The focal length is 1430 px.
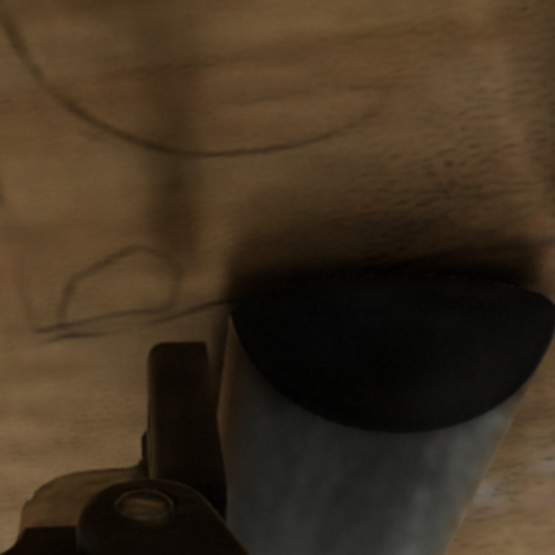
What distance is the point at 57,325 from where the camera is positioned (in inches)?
6.70

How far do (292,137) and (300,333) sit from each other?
0.03 meters

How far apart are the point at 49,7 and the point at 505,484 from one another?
0.12 metres

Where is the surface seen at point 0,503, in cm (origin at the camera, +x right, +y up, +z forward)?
(-4.1, -3.4, 21.0)

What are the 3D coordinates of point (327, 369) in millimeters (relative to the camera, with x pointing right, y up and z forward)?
(6, -10, 161)

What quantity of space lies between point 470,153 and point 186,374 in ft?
0.12

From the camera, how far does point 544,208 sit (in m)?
0.16

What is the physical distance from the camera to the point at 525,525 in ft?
0.75

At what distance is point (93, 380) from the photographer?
182mm

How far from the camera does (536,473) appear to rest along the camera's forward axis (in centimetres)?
21.3

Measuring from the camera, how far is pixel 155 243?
0.16 m

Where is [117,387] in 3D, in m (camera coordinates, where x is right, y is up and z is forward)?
(-0.021, -0.014, 0.183)

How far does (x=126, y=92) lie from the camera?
0.14 m

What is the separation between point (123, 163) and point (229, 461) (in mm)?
53

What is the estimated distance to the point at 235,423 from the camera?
0.575ft

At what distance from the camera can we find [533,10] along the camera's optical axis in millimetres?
131
